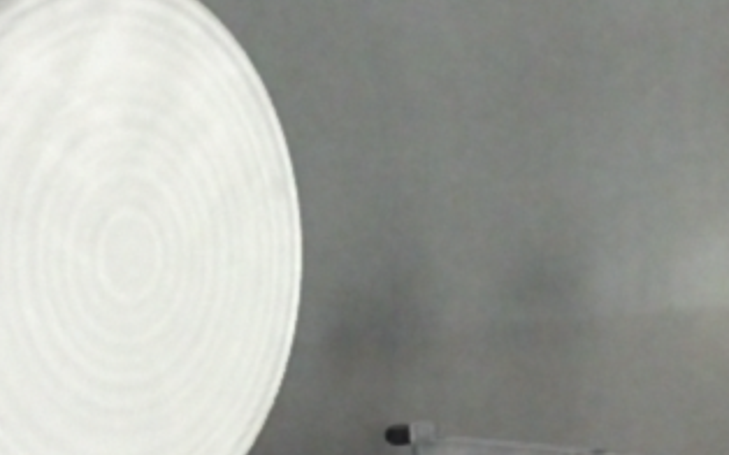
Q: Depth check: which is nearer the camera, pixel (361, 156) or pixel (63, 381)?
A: Pixel (63, 381) is nearer.
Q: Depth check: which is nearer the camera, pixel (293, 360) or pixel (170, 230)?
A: Pixel (170, 230) is nearer.
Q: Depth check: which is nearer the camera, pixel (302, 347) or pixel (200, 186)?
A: Pixel (200, 186) is nearer.
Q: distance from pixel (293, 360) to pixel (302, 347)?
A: Best guess: 1.0 inches.
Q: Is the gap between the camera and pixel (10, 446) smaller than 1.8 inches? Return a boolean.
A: False
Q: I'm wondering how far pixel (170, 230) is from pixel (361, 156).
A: 77.5 inches
